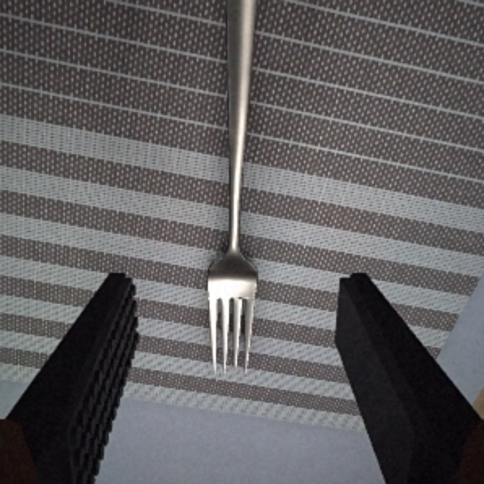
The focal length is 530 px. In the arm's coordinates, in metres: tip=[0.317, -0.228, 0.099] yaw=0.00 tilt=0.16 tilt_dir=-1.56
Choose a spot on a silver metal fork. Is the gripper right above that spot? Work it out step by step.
Silver metal fork: at (226, 275)
Going straight down, the gripper lands at: (234, 189)
Offset right in the picture ~ -0.003 m
Offset up in the picture ~ -0.046 m
Picture right, in the arm's axes = (cos(yaw), sin(yaw)) = (cos(0.00), sin(0.00)) = (1.000, 0.000)
Picture up, in the arm's axes = (-sin(yaw), cos(yaw)) = (0.000, 1.000)
Move = offset right * picture right + offset up * picture up = -0.003 * (1.000, 0.000) + (-0.046) * (0.000, 1.000) = (-0.003, -0.046) m
Goal = tip + move = (0.317, -0.228) + (-0.003, -0.046) = (0.314, -0.274) m
Length of the move = sqrt((-0.003)**2 + (-0.046)**2) = 0.046 m
Lined up (within 0.02 m)? 0.046 >= 0.02, so no
